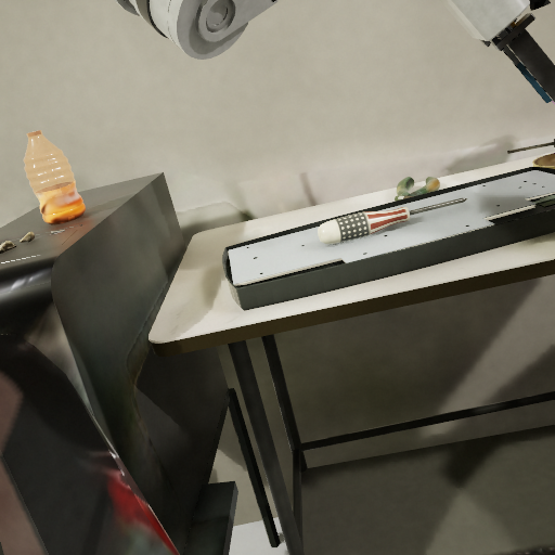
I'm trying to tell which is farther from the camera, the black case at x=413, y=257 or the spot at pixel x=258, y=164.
The spot at pixel x=258, y=164 lies farther out.
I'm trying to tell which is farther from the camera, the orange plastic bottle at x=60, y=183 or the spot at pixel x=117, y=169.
The spot at pixel x=117, y=169 lies farther out.
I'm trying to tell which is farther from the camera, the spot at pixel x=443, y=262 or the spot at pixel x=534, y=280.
The spot at pixel x=534, y=280 lies farther out.
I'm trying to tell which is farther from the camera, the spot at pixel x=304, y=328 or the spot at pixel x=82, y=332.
The spot at pixel x=304, y=328 lies farther out.
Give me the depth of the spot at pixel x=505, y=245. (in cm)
It's 60.0cm away.
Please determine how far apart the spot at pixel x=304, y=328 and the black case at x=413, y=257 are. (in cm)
Around 48.5cm, point to point.
